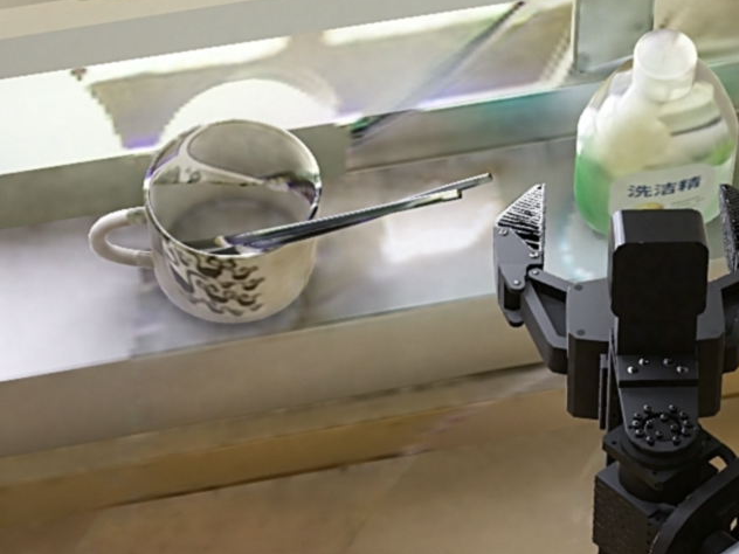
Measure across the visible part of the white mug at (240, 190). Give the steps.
Real size ≈ 12.1 cm
Edges: (171, 300), (281, 127)
Size in the image = √((281 - 171)² + (300 - 127)²) = 205 px
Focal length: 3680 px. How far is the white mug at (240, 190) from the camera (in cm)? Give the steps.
Depth = focal length × real size / size in the image = 3680 × 12.1 / 205 = 217.2 cm
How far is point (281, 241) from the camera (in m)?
2.05
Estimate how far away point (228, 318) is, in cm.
212.4
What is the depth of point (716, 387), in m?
1.87
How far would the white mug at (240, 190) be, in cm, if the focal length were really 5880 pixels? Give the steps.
Depth = focal length × real size / size in the image = 5880 × 12.1 / 205 = 347.1 cm
